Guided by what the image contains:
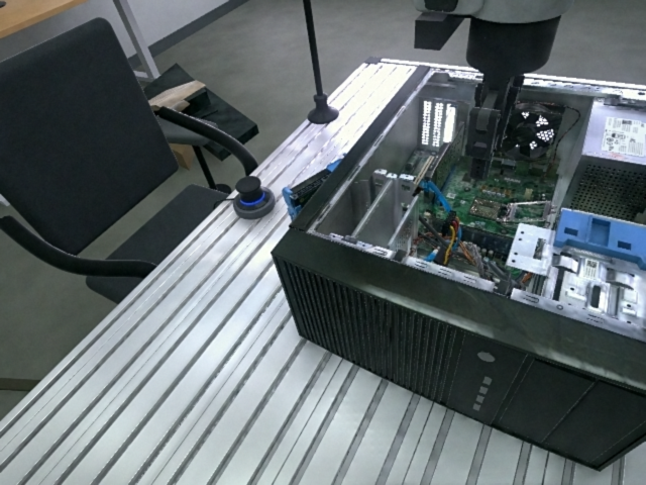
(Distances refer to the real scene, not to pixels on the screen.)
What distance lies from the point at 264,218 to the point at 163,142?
25.90 inches

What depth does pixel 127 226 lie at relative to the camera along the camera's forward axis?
192.7 cm

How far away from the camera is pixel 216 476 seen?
449 mm

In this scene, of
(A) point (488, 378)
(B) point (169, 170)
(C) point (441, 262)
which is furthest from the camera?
(B) point (169, 170)

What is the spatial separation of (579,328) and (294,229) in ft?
0.904

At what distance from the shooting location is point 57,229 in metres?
0.991

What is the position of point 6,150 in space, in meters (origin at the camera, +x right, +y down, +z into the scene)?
(-0.680, -0.198, 0.850)

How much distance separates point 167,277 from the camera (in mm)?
648

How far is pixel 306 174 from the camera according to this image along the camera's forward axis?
787 mm

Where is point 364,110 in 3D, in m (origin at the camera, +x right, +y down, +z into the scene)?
(0.098, -0.307, 0.922)

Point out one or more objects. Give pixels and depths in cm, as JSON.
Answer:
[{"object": "blue sata data cable", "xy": [428, 186], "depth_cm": 41.0}, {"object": "power cable", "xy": [442, 261], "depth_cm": 41.2}, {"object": "control knob", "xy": [261, 201], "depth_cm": 71.1}]

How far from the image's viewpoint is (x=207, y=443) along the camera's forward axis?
463 mm

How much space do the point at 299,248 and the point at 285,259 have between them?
0.019 meters

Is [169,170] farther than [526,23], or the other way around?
[169,170]

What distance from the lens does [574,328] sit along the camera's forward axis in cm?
31.4

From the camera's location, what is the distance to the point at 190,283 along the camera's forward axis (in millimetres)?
633

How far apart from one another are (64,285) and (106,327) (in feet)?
4.498

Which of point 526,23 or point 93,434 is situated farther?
point 93,434
